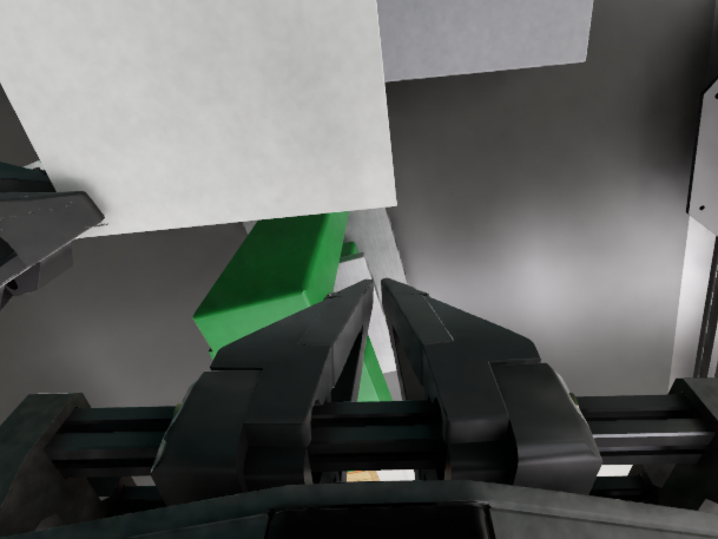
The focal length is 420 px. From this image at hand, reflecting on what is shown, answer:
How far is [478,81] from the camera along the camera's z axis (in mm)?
300

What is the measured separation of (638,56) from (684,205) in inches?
5.28

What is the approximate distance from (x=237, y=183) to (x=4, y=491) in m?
0.11

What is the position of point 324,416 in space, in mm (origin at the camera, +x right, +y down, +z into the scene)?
(-7, 30, 87)

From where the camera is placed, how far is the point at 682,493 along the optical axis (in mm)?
85

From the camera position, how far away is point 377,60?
0.451ft

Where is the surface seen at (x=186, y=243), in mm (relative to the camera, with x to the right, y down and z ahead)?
(-151, -23, 379)

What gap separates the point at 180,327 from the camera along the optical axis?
0.43 m

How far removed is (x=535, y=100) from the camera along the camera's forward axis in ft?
0.99

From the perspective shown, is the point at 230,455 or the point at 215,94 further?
the point at 215,94

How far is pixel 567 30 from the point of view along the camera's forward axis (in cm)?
21.2

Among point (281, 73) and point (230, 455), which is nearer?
point (230, 455)

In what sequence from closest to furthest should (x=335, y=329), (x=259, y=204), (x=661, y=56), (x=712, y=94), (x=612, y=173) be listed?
(x=335, y=329) < (x=259, y=204) < (x=712, y=94) < (x=661, y=56) < (x=612, y=173)

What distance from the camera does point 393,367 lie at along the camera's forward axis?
1.081 ft

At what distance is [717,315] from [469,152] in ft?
0.92

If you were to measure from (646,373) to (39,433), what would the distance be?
50.8 cm

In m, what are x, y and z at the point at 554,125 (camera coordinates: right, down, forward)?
(0.151, -0.111, 0.311)

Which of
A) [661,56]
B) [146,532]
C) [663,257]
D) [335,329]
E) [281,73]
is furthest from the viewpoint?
[663,257]

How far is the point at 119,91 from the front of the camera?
0.487 ft

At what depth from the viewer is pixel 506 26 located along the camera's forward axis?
21.3 cm

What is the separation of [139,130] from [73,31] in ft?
0.11

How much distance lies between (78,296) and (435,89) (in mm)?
375

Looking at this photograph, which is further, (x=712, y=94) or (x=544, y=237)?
(x=544, y=237)
